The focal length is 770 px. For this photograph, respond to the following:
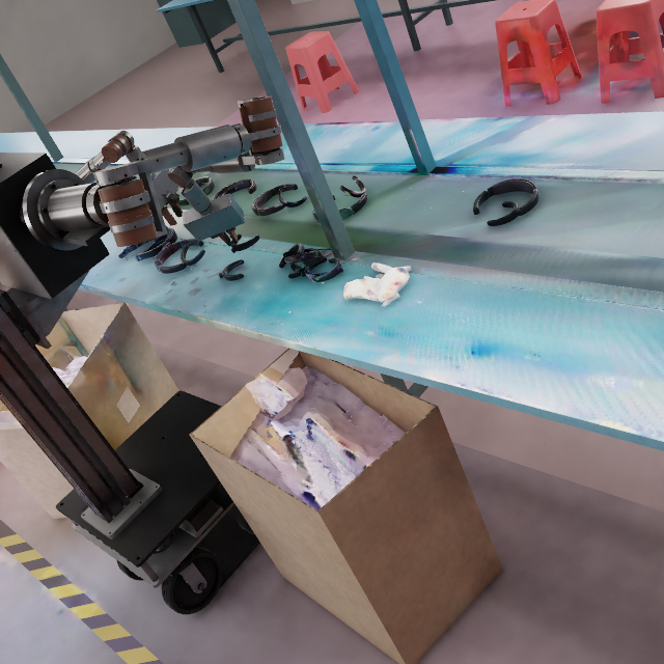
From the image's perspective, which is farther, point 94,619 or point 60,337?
point 60,337

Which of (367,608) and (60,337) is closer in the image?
(367,608)

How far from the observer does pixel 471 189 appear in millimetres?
2087

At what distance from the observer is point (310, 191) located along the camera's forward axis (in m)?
1.929

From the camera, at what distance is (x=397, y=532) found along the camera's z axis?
1.708 metres

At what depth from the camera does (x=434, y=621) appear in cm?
187.9

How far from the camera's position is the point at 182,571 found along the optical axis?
2.145 meters

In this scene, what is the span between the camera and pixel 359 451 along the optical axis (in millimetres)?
1876

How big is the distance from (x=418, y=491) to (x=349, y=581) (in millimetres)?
257

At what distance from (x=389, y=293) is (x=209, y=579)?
105.6cm

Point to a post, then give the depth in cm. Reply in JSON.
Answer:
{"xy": [323, 203], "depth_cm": 193.6}

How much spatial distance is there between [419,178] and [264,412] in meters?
0.835

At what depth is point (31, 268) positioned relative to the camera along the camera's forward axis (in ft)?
5.680

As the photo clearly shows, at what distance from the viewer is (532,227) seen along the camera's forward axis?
182.6cm

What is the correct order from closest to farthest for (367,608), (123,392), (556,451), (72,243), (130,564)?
(72,243) → (367,608) → (130,564) → (556,451) → (123,392)

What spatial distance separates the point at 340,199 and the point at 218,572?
3.825ft

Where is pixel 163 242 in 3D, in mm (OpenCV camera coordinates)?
(-551, -293, 2519)

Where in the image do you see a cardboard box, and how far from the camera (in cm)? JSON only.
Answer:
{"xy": [389, 526], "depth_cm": 168.6}

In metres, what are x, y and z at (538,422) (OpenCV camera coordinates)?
(0.632, 0.277, 2.353)
